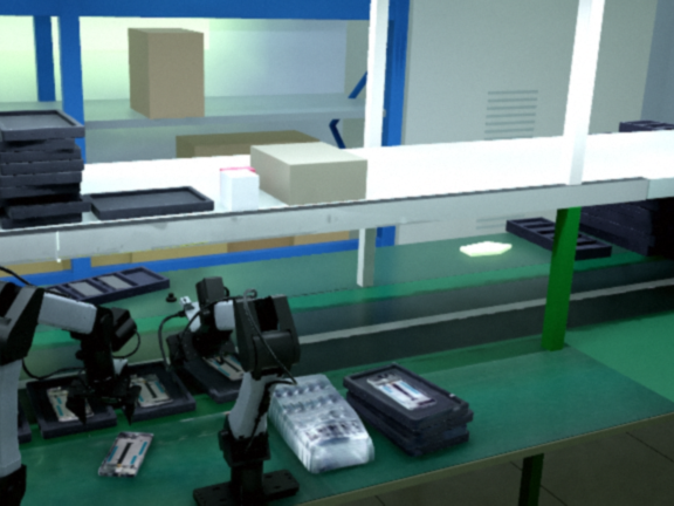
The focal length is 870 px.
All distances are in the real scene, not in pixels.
> what is distance between the spot at (368, 438) and the spot at (448, 339)
Approximately 2.4 ft.
> Which is farther away in this picture, the spot at (177, 281) or the translucent plastic package @ (344, 432)?
That's the spot at (177, 281).
> What's the distance between the spot at (177, 281) and the translucent plastic package @ (344, 432)?
3.9 ft or so.
> Find the depth of the spot at (87, 187).
Roughly 6.7 ft.
